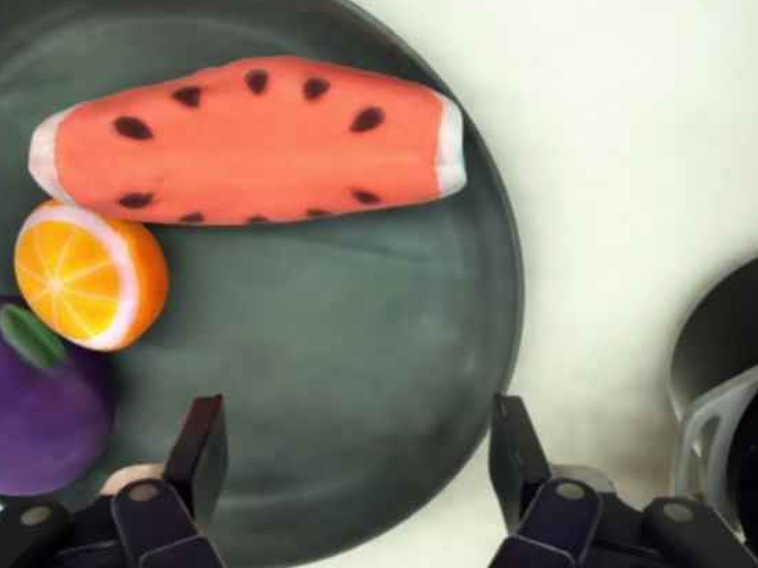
Q: Does the watermelon slice near [274, 131] measure less than 0.03 meters from side to side?
Options: No | Yes
A: No
Q: Along whichever side is longest, how long is the watermelon slice near [274, 131]?
Options: 0.214 meters | 0.079 meters | 0.351 meters | 0.130 meters
A: 0.130 meters
Q: What's the camera depth reading for the watermelon slice near [274, 131]?
Options: 0.105 meters | 0.224 meters | 1.021 meters | 0.479 meters
A: 0.224 meters
